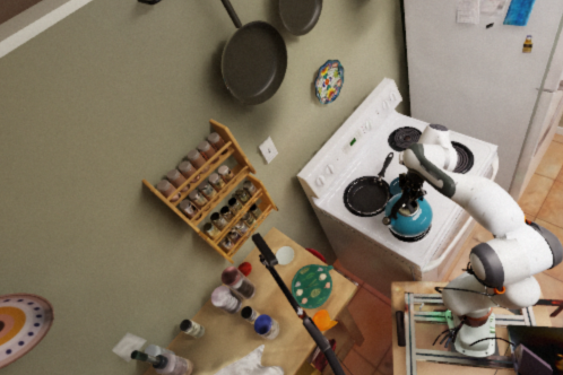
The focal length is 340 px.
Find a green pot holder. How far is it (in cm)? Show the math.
Position in the image: (317, 279)
Edge pixels: (310, 309), (313, 264)
Size in pixels = sqrt((313 - 310)^2 + (309 - 264)^2) = 45 px
True size: about 19.4 cm
Depth = focal length * true size / size in pixels = 340 * 19.4 / 45 = 146.6 cm
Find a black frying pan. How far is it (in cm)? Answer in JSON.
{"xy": [378, 193], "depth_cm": 170.1}
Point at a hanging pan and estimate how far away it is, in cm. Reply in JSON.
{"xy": [256, 60], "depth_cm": 120.0}
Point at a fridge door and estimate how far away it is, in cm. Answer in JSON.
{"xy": [537, 146], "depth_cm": 185.8}
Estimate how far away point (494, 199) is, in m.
0.869
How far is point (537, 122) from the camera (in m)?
1.719
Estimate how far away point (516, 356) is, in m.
1.217
